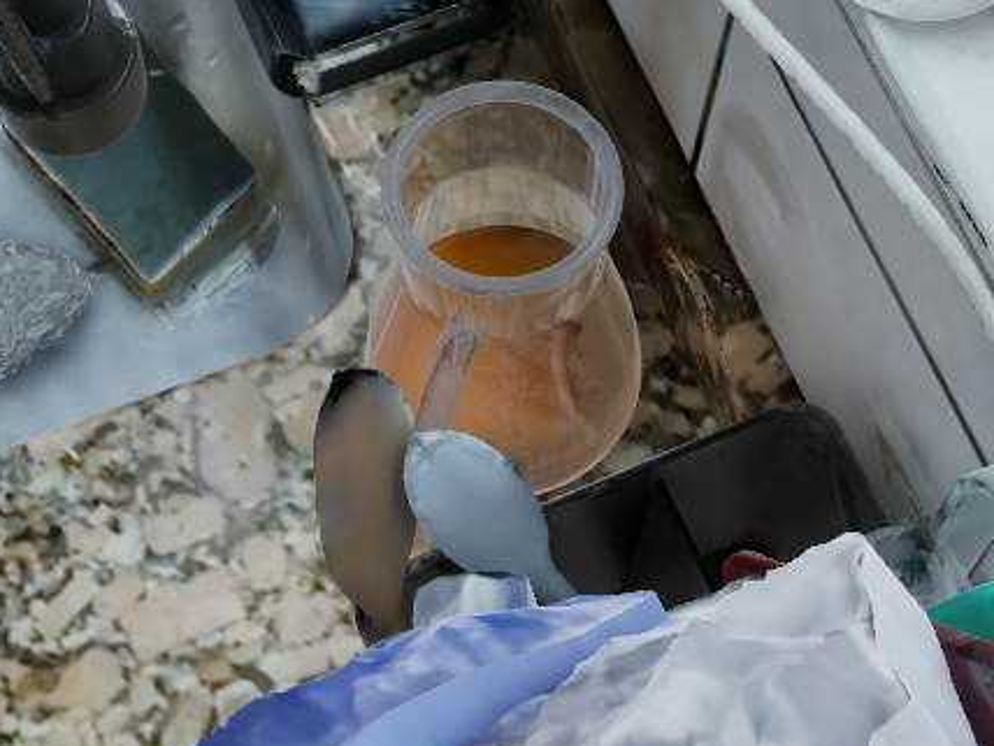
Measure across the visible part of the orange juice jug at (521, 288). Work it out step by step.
True span: about 8.8 cm
Edge pixels: (380, 288), (624, 288)
Span in pixels = 624 - 380 = 244 px
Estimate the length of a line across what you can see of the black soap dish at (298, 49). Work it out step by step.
True span: about 11.3 cm
Edge pixels: (239, 11), (510, 11)
Span in pixels = 510 - 239 = 271 px
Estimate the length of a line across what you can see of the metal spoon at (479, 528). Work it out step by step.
True span: about 3.4 cm
Edge pixels: (448, 555), (529, 487)
Span in pixels = sqrt((529 - 448)^2 + (555 - 487)^2) = 106 px
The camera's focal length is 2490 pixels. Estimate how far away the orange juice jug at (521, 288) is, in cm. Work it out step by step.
Depth = focal length * true span / span in pixels = 2490 * 8.8 / 244 = 89.8 cm
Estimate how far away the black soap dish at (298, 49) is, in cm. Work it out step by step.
Depth = focal length * true span / span in pixels = 2490 * 11.3 / 271 = 103.8 cm
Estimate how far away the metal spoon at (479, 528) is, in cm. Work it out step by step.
Depth = focal length * true span / span in pixels = 2490 * 3.4 / 106 = 79.9 cm
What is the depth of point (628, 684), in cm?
55.4
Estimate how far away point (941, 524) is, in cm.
69.5
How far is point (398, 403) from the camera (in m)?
0.773
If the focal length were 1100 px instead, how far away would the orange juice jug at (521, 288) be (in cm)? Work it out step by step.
Depth = focal length * true span / span in pixels = 1100 * 8.8 / 244 = 39.7 cm
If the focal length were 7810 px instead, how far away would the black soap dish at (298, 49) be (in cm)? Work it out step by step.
Depth = focal length * true span / span in pixels = 7810 * 11.3 / 271 = 325.7 cm
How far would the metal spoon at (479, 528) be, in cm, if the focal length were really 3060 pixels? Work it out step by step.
Depth = focal length * true span / span in pixels = 3060 * 3.4 / 106 = 98.2 cm
